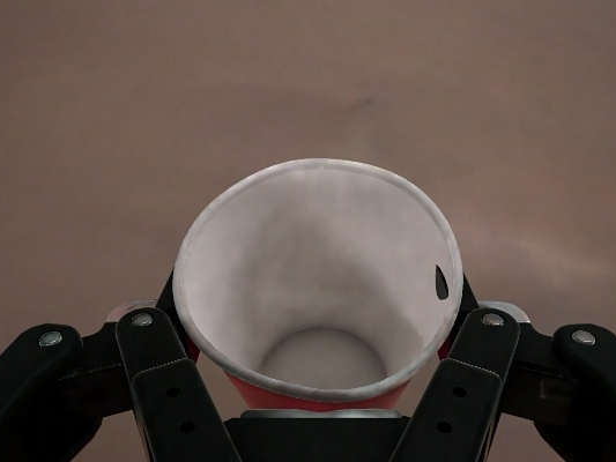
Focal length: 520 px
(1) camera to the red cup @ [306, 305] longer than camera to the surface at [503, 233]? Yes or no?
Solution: no
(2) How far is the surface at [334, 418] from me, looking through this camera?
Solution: approx. 9.5 centimetres
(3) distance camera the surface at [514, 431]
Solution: approx. 25.5 centimetres
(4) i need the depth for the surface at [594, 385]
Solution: approx. 10.3 centimetres
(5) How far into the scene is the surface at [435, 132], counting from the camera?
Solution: approx. 38.0 centimetres
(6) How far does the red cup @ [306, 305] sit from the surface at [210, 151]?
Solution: approx. 19.2 centimetres
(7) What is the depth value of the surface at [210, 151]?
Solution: approx. 36.3 centimetres
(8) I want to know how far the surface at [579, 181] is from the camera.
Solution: approx. 35.4 centimetres
